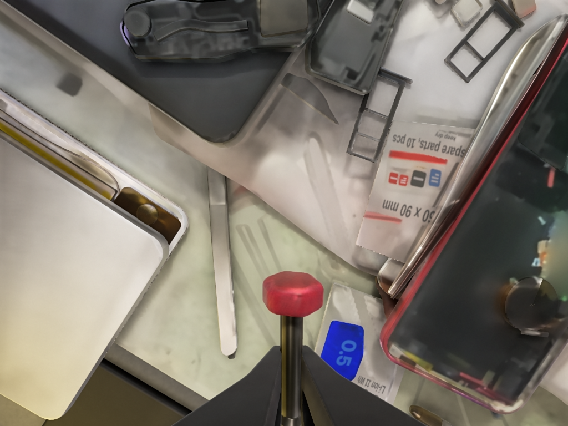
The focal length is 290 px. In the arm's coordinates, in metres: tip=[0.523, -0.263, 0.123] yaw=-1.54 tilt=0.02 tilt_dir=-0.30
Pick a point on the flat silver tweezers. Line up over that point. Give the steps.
Flat silver tweezers: pixel (222, 284)
Where the gripper would land: (287, 298)
Error right in the image: about -0.035 m
Error up in the image: about 0.010 m
Image right, in the arm's axes = (cos(yaw), sin(yaw)) = (cos(-1.54), sin(-1.54)) = (0.031, -1.000)
Image up, in the arm's axes = (-sin(yaw), cos(yaw)) = (1.000, 0.031)
Move = error right * image right + error up * image up = -0.035 * (0.031, -1.000) + 0.010 * (1.000, 0.031) = (0.009, 0.035) m
New position = tip + move = (0.523, -0.263) + (0.009, 0.035) = (0.532, -0.228) m
Length of the move = sqrt(0.009^2 + 0.035^2) = 0.036 m
Lined up to begin with (within 0.02 m)? 0.036 >= 0.02, so no
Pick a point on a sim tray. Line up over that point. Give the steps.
Sim tray: pixel (395, 79)
Where the gripper would land: (287, 298)
Error right in the image: about 0.045 m
Error up in the image: about 0.108 m
Image right, in the arm's axes = (cos(yaw), sin(yaw)) = (cos(-1.54), sin(-1.54)) = (0.031, -1.000)
Image up, in the arm's axes = (-sin(yaw), cos(yaw)) = (1.000, 0.031)
Move = error right * image right + error up * image up = 0.045 * (0.031, -1.000) + 0.108 * (1.000, 0.031) = (0.109, -0.042) m
New position = tip + move = (0.523, -0.263) + (0.109, -0.042) = (0.632, -0.305) m
Length of the move = sqrt(0.109^2 + (-0.042)^2) = 0.117 m
Lined up to begin with (within 0.02 m)? 0.117 >= 0.02, so no
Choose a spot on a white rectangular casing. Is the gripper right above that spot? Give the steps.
White rectangular casing: pixel (23, 121)
Where the gripper would land: (287, 298)
Error right in the image: about -0.129 m
Error up in the image: about 0.093 m
Image right, in the arm's axes = (cos(yaw), sin(yaw)) = (cos(-1.54), sin(-1.54)) = (0.031, -1.000)
Image up, in the arm's axes = (-sin(yaw), cos(yaw)) = (1.000, 0.031)
Move = error right * image right + error up * image up = -0.129 * (0.031, -1.000) + 0.093 * (1.000, 0.031) = (0.089, 0.132) m
New position = tip + move = (0.523, -0.263) + (0.089, 0.132) = (0.612, -0.131) m
Length of the move = sqrt(0.089^2 + 0.132^2) = 0.159 m
Lined up (within 0.02 m)? 0.159 >= 0.02, so no
